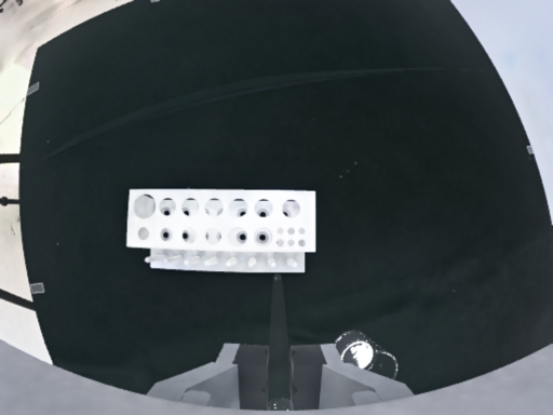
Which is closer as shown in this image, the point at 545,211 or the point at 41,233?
the point at 41,233

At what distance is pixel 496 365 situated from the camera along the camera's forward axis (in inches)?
14.99

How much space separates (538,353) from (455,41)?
728mm

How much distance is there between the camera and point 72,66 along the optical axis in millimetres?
409

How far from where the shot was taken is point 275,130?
41.2cm

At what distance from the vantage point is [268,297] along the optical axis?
0.38 meters

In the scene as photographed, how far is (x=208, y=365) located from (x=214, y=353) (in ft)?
1.18

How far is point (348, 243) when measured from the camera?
0.40m

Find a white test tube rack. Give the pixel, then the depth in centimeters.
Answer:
[152, 224], 29.8 centimeters

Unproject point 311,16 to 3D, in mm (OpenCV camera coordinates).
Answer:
(71, -385, 449)

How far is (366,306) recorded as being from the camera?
1.264 ft

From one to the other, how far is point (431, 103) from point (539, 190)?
1.249 feet

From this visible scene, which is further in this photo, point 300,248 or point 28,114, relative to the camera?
point 28,114

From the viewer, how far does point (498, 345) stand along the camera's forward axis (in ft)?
1.27

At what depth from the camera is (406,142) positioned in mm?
424

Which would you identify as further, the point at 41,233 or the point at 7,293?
the point at 7,293

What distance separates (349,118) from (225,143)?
8.16 inches

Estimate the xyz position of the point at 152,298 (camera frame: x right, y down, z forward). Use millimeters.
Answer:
(-189, 140, 368)
